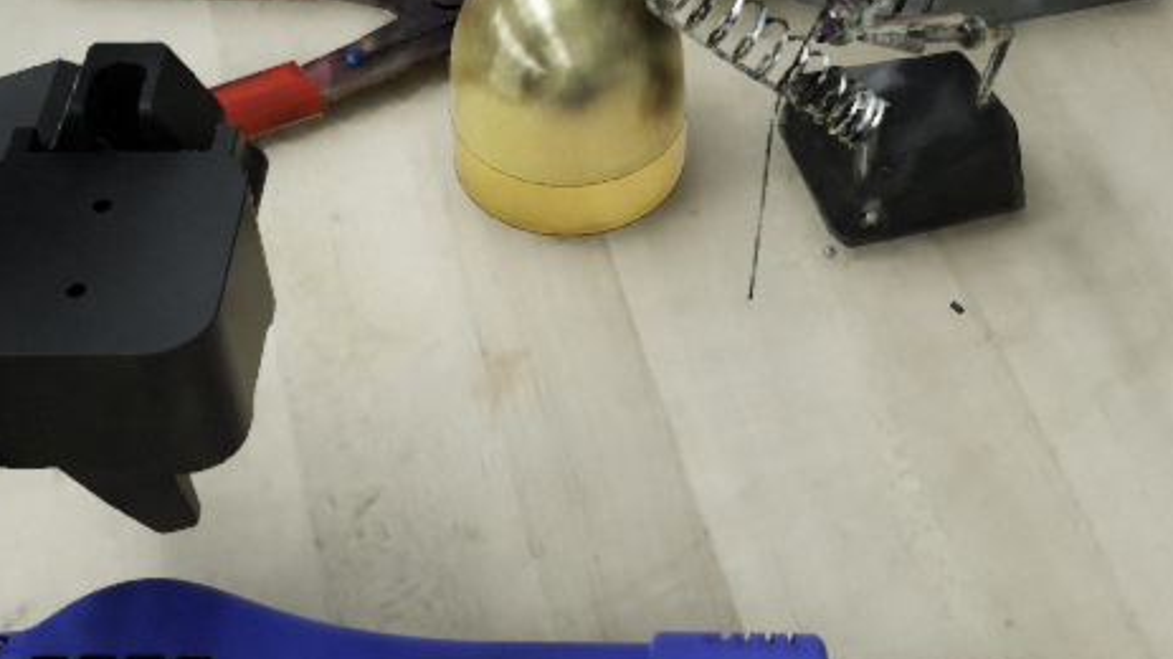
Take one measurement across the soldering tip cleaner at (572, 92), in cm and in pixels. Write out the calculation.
Real span ≈ 6.4 cm
Opposite edges: (450, 92), (686, 92)
Span in the image = 686 − 450 = 236 px
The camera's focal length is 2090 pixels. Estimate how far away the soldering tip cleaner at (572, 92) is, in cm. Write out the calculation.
Distance = focal length × real span ÷ span in the image = 2090 × 6.4 ÷ 236 = 56.7 cm
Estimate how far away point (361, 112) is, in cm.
60.8
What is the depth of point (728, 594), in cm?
50.0
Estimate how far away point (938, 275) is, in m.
0.576
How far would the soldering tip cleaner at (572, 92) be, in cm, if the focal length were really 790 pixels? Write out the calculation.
Distance = focal length × real span ÷ span in the image = 790 × 6.4 ÷ 236 = 21.4 cm
